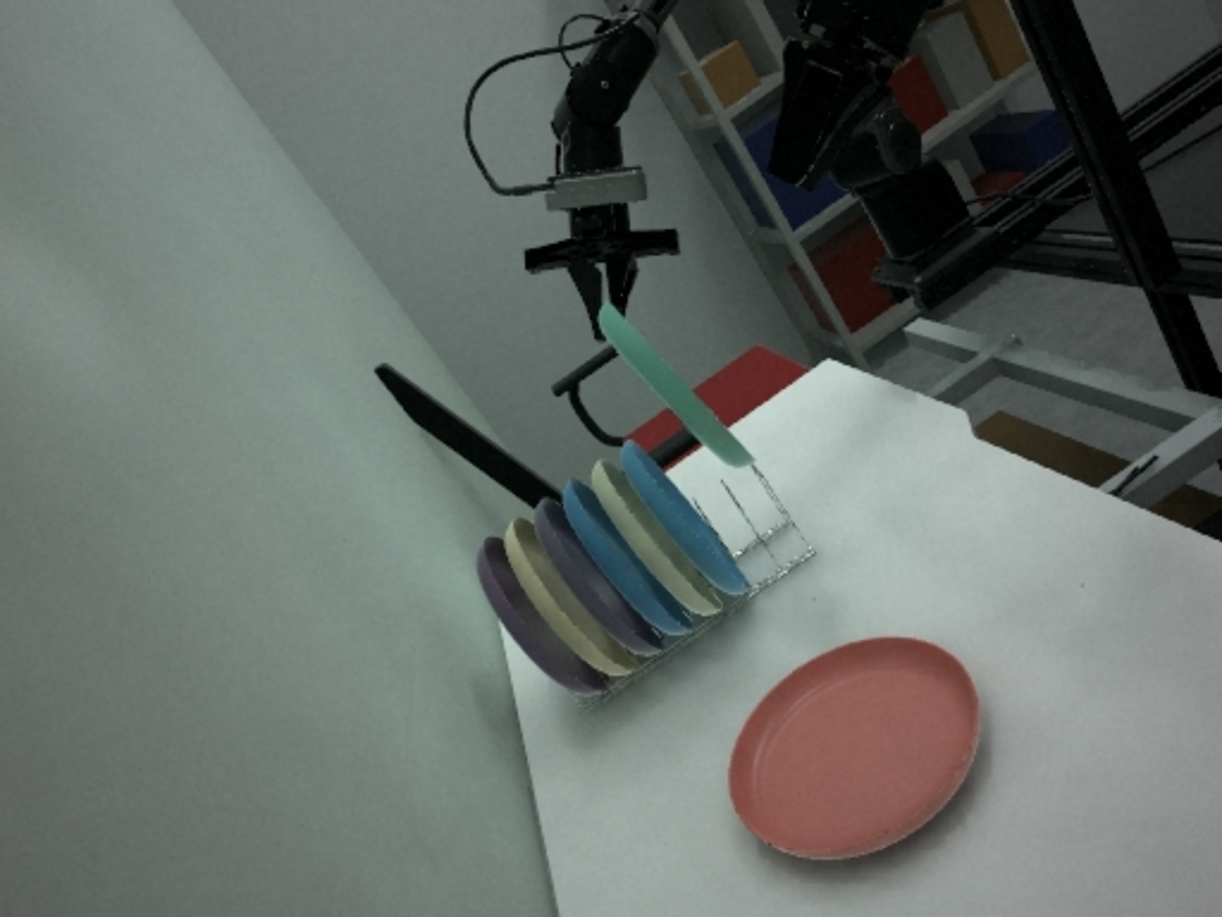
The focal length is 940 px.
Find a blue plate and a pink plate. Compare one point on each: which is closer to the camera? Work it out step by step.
Blue plate: at (650, 483), depth ≈ 88.3 cm
Pink plate: at (834, 734), depth ≈ 72.8 cm
Compare the depths: 72.8 < 88.3
Closer: pink plate
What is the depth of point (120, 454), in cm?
57.9
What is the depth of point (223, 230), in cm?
129.4
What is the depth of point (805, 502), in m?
1.054
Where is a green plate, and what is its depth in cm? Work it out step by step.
Position in the image: (638, 354)
Opposite edges: (599, 312), (743, 468)
Apparent span = √((743 − 599)² + (468 − 312)²) = 212 px
Actual span ≈ 18.5 cm
Depth = focal length × actual span / apparent span = 940 × 18.5 / 212 = 82.0 cm
